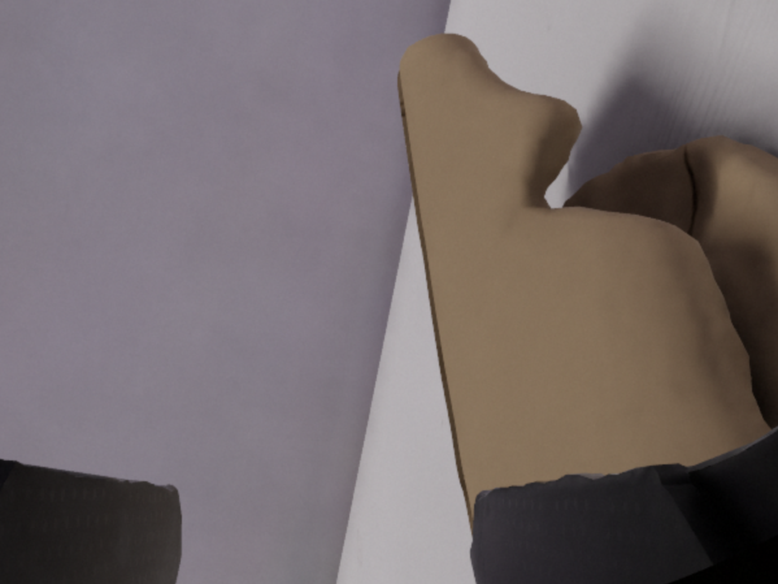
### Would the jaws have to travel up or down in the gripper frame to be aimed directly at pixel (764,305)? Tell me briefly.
The gripper should go down.

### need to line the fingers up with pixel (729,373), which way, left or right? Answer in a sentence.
Relative to the end effector, pixel (729,373) falls on the right.

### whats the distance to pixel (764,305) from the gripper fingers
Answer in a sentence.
The Euclidean distance from the gripper fingertips to pixel (764,305) is 14.8 centimetres.

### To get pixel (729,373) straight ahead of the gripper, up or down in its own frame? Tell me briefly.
You'd move down.

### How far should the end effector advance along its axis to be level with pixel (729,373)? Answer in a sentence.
Measured along the approach axis, the fingertips are short of pixel (729,373) by 7.0 centimetres.

